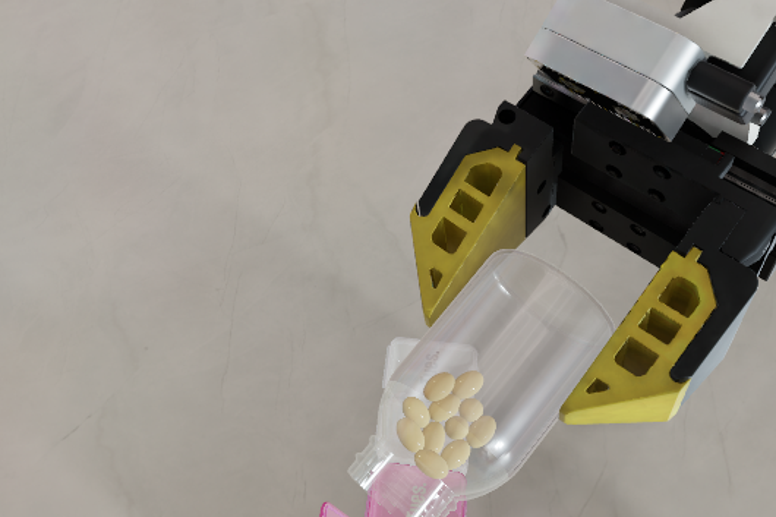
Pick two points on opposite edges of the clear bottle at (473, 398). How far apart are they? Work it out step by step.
Physical span ≈ 9.3 cm
Edges: (383, 507), (573, 279)
Span in pixels = √((573 − 383)² + (507 − 279)²) = 297 px
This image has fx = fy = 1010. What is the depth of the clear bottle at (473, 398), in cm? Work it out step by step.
Distance = focal length × physical span / span in pixels = 1010 × 9.3 / 297 = 31.6 cm
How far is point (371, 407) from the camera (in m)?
0.46
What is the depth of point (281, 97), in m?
0.56
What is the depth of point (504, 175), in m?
0.34
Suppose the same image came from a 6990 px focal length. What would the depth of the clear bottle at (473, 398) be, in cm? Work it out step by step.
Distance = focal length × physical span / span in pixels = 6990 × 9.3 / 297 = 218.9 cm
